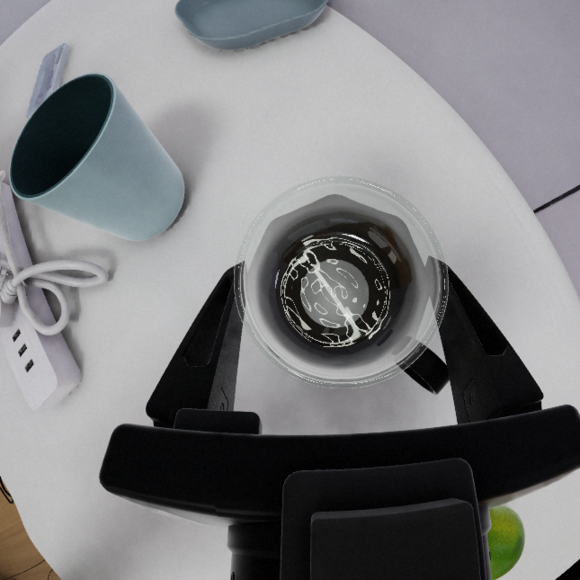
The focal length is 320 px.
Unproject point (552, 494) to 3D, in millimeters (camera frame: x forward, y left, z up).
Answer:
(161, -225, -170)

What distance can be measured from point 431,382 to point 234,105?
23.2 centimetres

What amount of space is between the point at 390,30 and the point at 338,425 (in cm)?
31.3

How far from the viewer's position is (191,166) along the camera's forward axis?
8.39 inches

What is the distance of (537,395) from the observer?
62 mm

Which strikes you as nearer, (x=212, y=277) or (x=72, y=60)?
(x=212, y=277)

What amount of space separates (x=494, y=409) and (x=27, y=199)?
191 mm

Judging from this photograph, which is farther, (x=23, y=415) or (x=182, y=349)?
(x=23, y=415)

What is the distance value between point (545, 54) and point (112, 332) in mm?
332

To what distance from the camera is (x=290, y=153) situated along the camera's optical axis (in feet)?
0.683

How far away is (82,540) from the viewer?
0.185m

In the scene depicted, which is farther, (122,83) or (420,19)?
(122,83)

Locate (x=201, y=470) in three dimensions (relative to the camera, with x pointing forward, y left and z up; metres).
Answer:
(0.048, 0.016, -0.032)

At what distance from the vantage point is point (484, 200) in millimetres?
194

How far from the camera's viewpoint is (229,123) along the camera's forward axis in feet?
0.706

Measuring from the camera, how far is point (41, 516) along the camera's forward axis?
0.626ft

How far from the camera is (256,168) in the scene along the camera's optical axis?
0.209 metres
